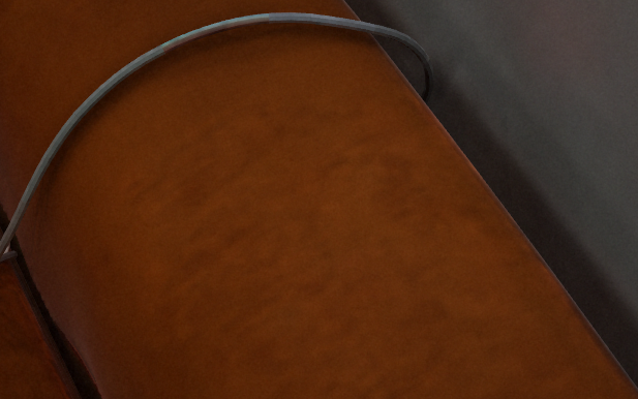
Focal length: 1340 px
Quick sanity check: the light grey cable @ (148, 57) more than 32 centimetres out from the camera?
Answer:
Yep.
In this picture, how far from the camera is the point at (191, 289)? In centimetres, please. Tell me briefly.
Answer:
60.2 centimetres from the camera.
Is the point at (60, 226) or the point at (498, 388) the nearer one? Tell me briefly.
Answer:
Closer: the point at (498, 388)
